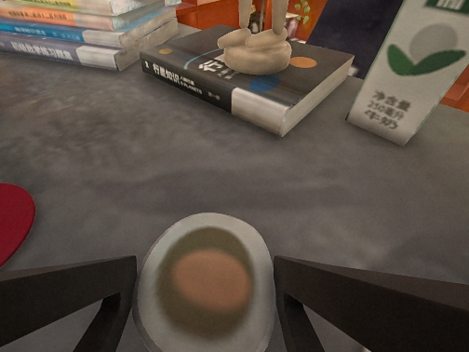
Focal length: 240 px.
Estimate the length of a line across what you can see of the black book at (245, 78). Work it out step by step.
Physical size: about 22.6 cm
Opposite edges: (138, 54), (325, 97)
Size in the image = sqrt((325 - 138)^2 + (97 - 54)^2) = 192 px
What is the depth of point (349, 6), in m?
0.647
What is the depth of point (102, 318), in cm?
7.1
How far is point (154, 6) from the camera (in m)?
0.392
